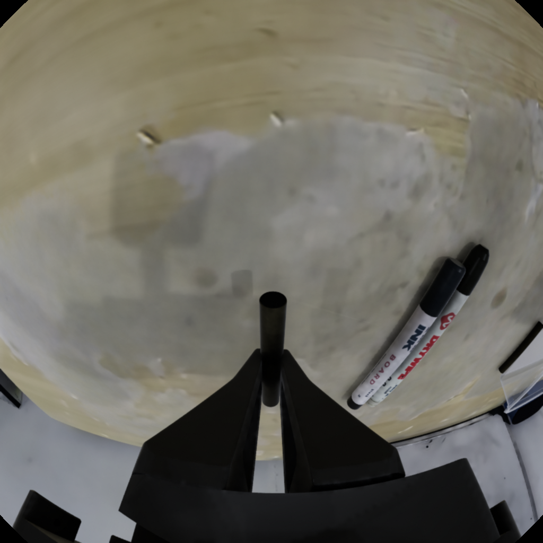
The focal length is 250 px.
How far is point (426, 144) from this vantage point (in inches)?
3.43

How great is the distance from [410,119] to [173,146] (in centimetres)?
10.2

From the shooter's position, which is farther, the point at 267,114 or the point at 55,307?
the point at 55,307

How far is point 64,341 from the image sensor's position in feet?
0.547

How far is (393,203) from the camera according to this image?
104 mm

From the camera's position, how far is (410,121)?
0.083 m

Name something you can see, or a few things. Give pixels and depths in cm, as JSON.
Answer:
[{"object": "white marker", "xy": [421, 323], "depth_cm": 12.7}]

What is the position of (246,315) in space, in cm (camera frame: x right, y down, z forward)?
(-1.4, 2.5, 14.0)

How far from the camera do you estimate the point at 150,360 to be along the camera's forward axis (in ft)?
0.553

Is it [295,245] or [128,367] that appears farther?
[128,367]

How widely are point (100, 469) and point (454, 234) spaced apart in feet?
2.068

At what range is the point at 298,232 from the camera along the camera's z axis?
11.3cm

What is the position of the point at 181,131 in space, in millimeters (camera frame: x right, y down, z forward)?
(-37, -57, 88)

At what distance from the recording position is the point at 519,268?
121 millimetres

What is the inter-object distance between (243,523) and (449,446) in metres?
0.431

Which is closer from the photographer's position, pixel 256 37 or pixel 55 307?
pixel 256 37

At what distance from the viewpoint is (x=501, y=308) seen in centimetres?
14.2

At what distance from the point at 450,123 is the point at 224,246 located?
12.4 cm
